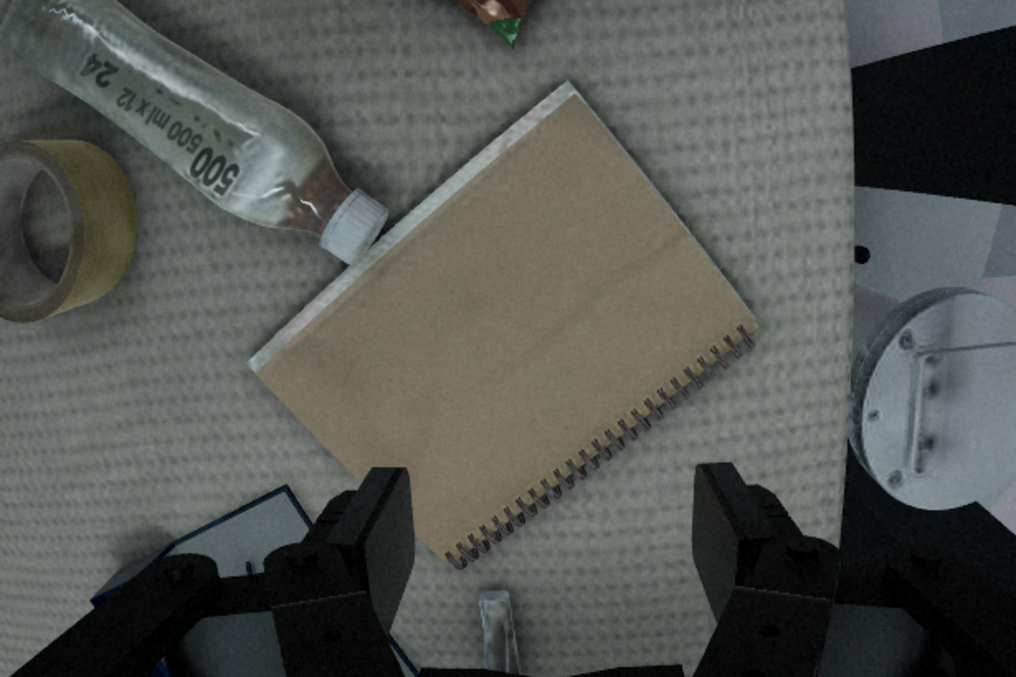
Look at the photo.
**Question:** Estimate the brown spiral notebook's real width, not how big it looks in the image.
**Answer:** 0.203 m

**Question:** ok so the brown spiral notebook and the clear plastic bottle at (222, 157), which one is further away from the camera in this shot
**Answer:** the brown spiral notebook

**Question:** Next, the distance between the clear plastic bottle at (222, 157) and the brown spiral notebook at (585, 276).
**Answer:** 0.173 m

